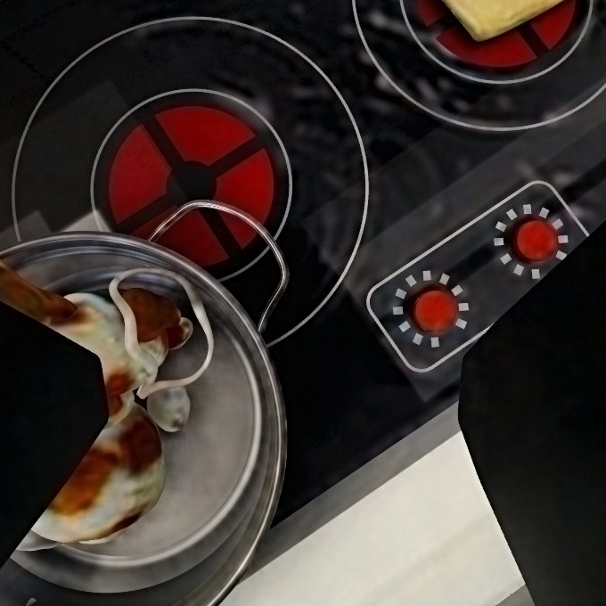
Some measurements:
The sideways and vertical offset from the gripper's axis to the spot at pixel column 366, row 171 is 0.7 in to the right and 0.8 in up.
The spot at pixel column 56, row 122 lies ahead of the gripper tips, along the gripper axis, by 3.7 in.
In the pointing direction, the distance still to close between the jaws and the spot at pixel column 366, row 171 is 3.5 in.
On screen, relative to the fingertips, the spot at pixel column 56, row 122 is higher.
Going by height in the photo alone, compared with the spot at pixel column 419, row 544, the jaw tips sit higher.
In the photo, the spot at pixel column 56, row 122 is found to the left of the gripper.
